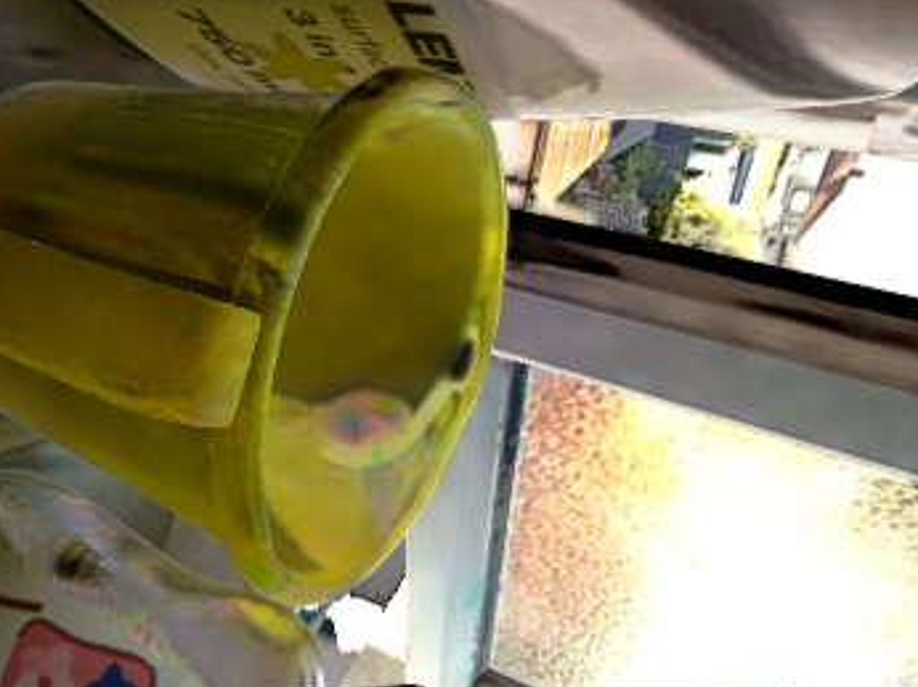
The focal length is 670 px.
Looking at the picture, what's the actual width of the yellow jug? Measure in inches. A rough figure will do. -> 4 inches
